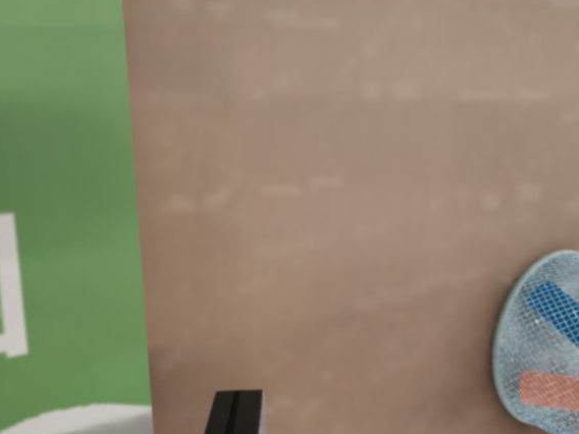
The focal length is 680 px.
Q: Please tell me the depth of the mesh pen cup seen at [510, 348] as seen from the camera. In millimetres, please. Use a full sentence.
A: The z-distance from the camera to the mesh pen cup seen at [510, 348] is 282 mm.
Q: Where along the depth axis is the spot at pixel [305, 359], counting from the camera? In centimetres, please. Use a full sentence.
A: The depth of the spot at pixel [305, 359] is 23.7 cm.
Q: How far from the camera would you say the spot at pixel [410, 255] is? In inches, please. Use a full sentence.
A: In this image, the depth of the spot at pixel [410, 255] is roughly 10.1 in.
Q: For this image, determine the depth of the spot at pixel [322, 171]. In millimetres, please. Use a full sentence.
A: The spot at pixel [322, 171] appears at a camera distance of 230 mm.
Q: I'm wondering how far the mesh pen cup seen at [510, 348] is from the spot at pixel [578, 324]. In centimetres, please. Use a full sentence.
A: The 3D distance between the spot at pixel [578, 324] and the mesh pen cup seen at [510, 348] comes to 2.9 cm.
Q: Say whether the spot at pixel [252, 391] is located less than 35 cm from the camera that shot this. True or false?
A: true
